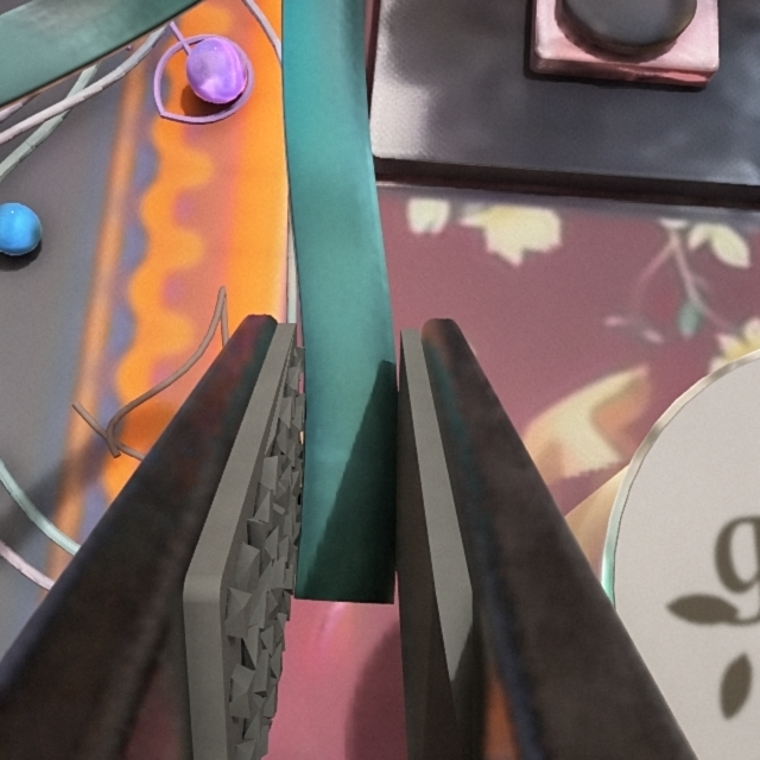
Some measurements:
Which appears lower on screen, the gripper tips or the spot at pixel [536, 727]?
In the image, the spot at pixel [536, 727] appears lower than the gripper tips.

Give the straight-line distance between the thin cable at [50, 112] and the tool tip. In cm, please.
The thin cable at [50, 112] is 22 cm away.

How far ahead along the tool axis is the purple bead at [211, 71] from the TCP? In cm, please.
20 cm from the fingertips.

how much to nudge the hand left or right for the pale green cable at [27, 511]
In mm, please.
Just about 101 mm to the left.

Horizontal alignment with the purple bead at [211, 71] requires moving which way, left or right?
Looks like left.

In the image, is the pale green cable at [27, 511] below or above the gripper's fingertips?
In the image, the pale green cable at [27, 511] is below the gripper's fingertips.

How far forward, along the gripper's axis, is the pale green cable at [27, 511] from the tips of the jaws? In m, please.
0.12 m in the pointing direction.

